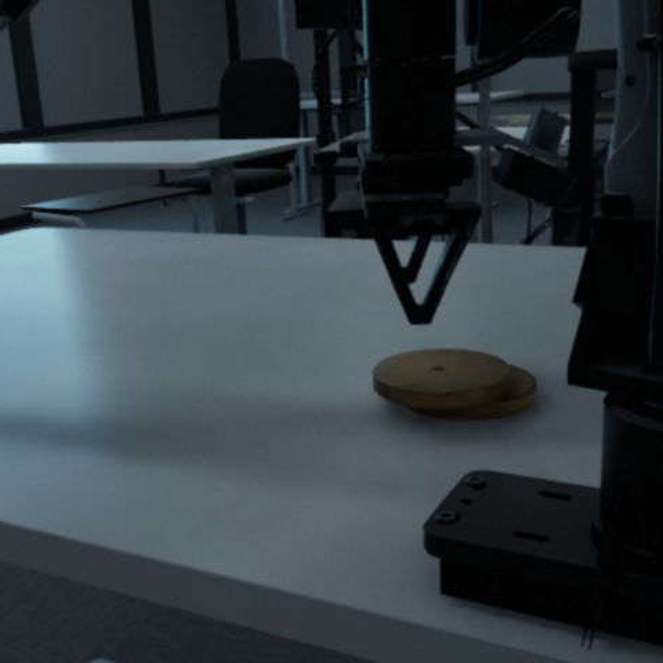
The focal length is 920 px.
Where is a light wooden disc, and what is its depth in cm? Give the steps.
Location: (424, 379)
Edges: (373, 378), (509, 378)
Apparent size = 509 − 373 = 136 px
True size ≈ 8.7 cm
Distance from the camera = focal length × true size ÷ apparent size = 920 × 8.7 ÷ 136 = 58.9 cm
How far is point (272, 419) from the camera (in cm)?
60.5
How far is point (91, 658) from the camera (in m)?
1.561
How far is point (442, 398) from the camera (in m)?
0.572
